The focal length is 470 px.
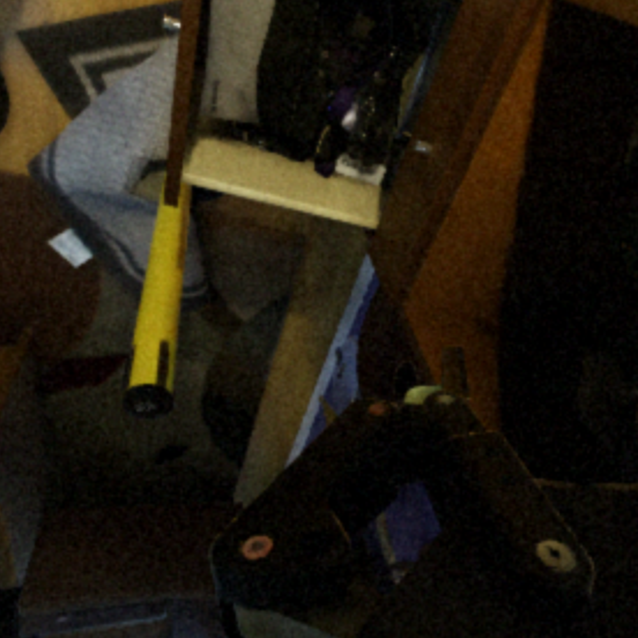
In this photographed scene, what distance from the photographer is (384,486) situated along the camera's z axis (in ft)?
0.39

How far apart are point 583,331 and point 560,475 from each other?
0.32 meters

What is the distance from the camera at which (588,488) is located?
0.09 metres

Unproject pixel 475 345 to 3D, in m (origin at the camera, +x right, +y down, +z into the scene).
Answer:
(0.211, 0.038, 0.554)

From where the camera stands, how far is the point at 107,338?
1.96 meters

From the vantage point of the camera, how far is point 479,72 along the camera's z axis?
44.9 cm

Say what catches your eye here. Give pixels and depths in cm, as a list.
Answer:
- cabinet drawer (493, 35): 43.4 cm

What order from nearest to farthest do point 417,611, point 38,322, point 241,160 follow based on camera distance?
1. point 417,611
2. point 241,160
3. point 38,322

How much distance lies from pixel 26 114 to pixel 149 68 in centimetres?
39.0

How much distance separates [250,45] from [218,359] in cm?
158.1

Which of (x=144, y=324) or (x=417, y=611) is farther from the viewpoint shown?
(x=144, y=324)

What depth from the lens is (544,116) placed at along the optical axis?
17.53 inches

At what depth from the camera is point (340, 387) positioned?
5.388ft

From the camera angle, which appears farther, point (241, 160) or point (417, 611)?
point (241, 160)

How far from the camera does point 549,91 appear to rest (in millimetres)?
431

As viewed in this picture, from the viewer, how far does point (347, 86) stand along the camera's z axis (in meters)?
0.70

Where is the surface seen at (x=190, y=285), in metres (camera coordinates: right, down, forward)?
(-0.363, -0.090, 1.779)

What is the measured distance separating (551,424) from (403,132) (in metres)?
0.50
